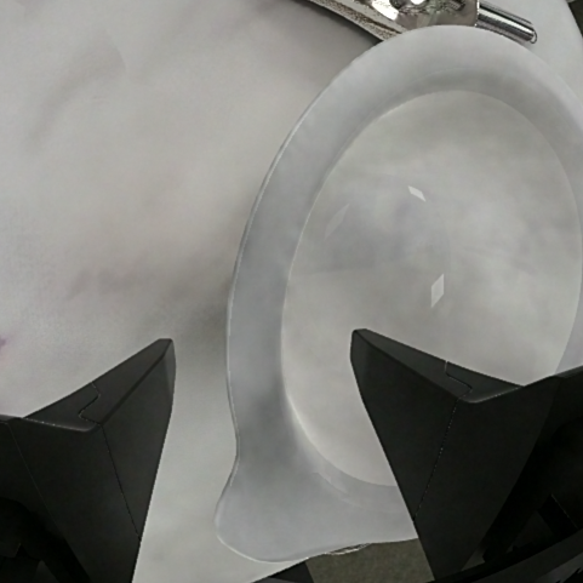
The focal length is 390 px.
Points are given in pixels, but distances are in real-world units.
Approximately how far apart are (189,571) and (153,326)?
240 mm

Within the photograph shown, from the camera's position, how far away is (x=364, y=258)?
0.821ft

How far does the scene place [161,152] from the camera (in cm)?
20.3

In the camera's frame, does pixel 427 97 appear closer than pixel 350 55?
Yes

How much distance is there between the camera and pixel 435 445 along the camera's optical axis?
0.234 feet

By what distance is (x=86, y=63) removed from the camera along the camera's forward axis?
17.6 cm

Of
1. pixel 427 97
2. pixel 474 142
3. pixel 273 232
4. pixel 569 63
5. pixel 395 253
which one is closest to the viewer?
pixel 273 232

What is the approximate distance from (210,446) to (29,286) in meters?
0.161

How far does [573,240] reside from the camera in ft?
0.585

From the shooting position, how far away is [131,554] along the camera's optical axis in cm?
6.4

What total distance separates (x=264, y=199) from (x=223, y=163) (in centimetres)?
13.3

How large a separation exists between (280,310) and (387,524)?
0.111 meters

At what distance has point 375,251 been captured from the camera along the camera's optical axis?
0.252m

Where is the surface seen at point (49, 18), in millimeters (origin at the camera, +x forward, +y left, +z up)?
(160, 145, 166)

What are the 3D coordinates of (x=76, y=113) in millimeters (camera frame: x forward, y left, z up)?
(182, 123, 102)

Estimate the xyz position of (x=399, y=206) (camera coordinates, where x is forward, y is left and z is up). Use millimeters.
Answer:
(244, -72, 54)

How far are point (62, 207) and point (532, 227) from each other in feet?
0.920

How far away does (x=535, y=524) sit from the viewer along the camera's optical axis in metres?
0.044

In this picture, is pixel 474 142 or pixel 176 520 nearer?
pixel 474 142

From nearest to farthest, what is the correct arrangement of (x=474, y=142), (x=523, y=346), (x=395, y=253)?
(x=474, y=142) → (x=523, y=346) → (x=395, y=253)

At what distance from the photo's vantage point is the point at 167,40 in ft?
0.617

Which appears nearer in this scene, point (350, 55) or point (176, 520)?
point (350, 55)

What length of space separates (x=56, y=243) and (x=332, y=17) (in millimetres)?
233
